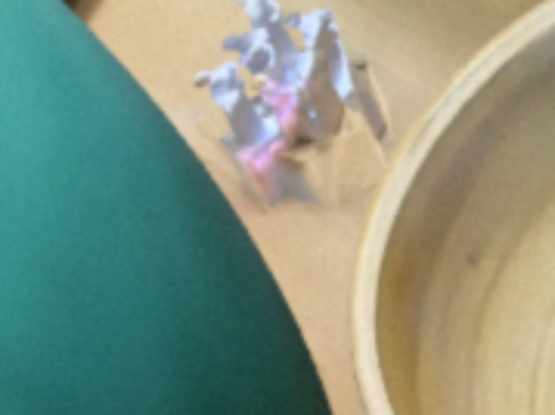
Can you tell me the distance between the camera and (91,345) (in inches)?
9.93

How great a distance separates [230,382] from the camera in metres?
0.291

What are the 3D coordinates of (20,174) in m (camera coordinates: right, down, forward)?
(-0.046, -0.006, 0.256)

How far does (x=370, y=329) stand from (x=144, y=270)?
0.165 m

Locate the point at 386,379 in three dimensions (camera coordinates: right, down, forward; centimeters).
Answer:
(3.2, 5.1, 42.2)

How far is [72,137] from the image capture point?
0.279 meters

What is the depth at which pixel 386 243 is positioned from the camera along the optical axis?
45.9 centimetres

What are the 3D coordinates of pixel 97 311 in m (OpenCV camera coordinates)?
(-0.032, 0.019, 0.257)

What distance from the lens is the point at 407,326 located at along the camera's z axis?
456 millimetres

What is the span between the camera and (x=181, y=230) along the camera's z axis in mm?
302

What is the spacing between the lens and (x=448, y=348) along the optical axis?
0.472 m

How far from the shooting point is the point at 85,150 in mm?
280

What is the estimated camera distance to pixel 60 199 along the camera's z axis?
0.263 meters
